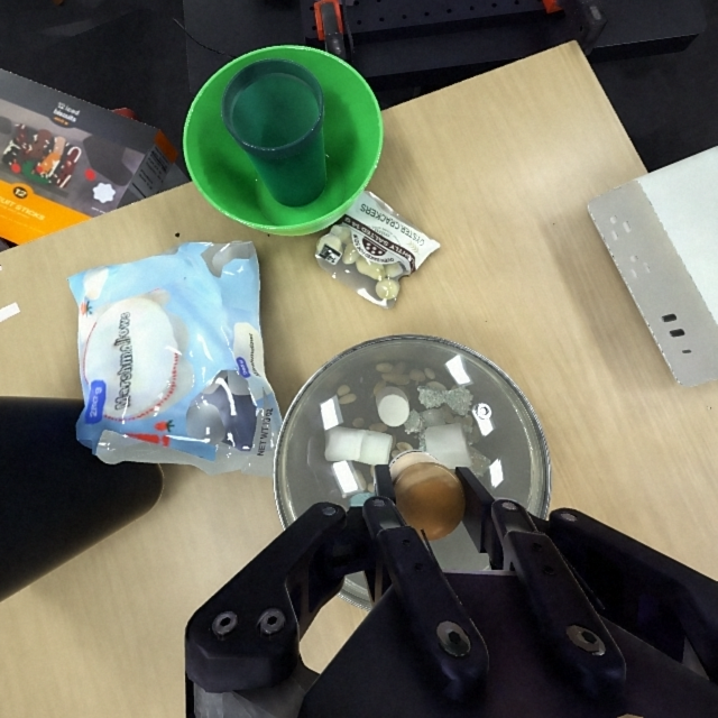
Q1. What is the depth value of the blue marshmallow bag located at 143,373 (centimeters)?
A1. 21.0

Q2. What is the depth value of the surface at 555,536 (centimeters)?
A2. 10.6

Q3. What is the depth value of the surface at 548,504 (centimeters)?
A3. 18.5

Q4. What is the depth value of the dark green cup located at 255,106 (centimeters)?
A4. 25.2

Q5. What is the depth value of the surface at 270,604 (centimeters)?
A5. 7.2

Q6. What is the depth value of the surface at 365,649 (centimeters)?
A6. 6.4

